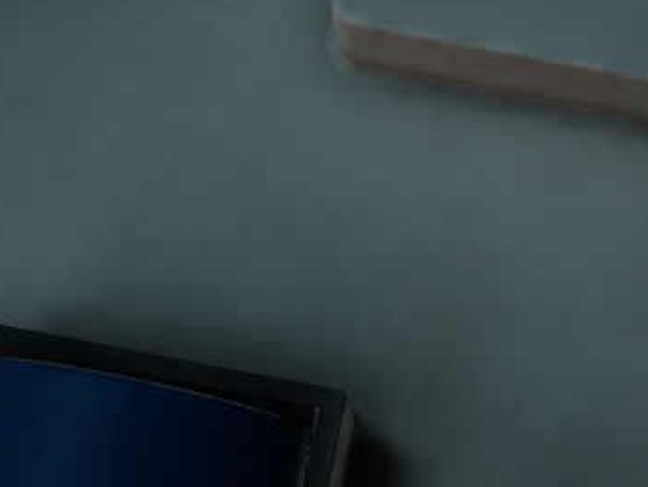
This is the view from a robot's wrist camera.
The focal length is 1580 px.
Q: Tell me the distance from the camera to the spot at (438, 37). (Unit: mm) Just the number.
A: 164
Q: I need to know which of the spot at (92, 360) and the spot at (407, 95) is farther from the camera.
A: spot at (407, 95)
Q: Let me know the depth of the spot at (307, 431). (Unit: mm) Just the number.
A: 159
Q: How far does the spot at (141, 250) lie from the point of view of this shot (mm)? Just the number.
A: 175
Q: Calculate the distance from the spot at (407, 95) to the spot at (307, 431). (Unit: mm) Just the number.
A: 41
